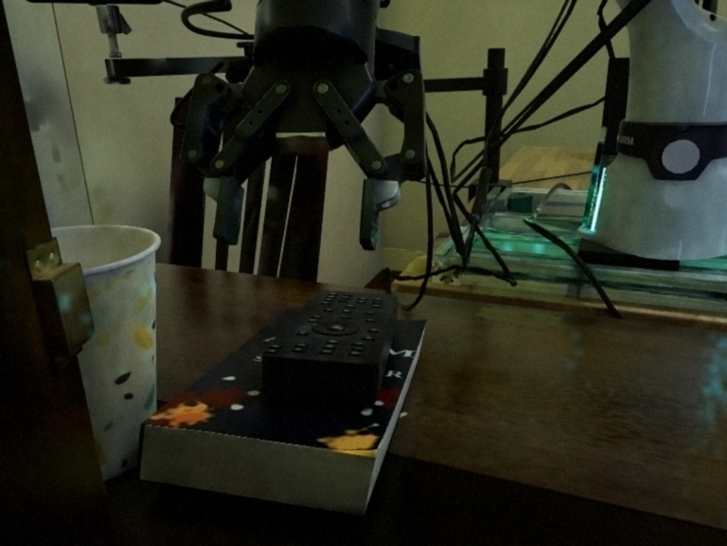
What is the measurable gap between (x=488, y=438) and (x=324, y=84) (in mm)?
222

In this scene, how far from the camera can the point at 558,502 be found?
25.7cm

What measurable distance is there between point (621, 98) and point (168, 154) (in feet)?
3.728

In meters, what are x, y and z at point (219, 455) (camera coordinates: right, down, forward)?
(-0.064, 0.080, 0.249)

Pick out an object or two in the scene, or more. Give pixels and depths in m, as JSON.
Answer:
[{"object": "remote control", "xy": [332, 361], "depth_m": 0.269}]

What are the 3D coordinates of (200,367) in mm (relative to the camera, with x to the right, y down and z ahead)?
(-115, 66, 400)

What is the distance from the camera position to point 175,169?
1.061m

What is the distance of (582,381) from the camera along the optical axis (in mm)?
395

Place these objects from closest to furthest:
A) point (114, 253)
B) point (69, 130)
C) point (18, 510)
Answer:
point (18, 510) < point (114, 253) < point (69, 130)

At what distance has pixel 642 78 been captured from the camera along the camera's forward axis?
59.3cm

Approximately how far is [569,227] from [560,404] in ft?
1.677

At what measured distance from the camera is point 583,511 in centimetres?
25.2

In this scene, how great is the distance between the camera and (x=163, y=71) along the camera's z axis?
2.701ft

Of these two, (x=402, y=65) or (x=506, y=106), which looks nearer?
(x=402, y=65)

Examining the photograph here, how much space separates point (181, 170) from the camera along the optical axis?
105.3cm

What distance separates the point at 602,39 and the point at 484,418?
0.388m

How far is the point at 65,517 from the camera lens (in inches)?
7.39

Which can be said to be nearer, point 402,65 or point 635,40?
point 402,65
